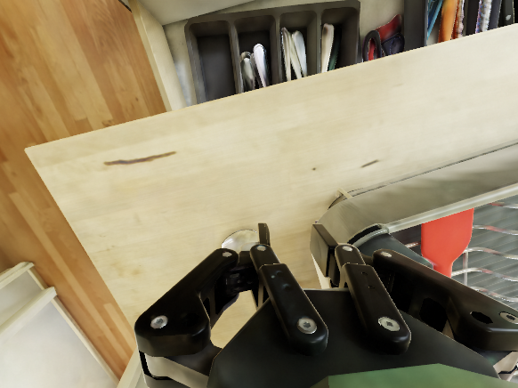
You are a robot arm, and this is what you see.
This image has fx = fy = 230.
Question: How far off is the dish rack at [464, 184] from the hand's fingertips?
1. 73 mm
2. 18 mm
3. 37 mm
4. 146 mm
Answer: 4

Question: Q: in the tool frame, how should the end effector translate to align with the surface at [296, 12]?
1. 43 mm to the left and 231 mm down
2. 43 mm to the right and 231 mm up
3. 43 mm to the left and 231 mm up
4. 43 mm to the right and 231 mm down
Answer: 2

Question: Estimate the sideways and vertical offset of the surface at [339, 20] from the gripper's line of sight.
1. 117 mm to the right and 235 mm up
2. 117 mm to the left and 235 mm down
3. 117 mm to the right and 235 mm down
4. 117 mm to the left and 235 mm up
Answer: 1

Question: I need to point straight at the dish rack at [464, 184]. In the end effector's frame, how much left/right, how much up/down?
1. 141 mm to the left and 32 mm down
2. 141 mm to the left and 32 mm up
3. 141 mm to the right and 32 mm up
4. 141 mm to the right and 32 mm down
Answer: 3

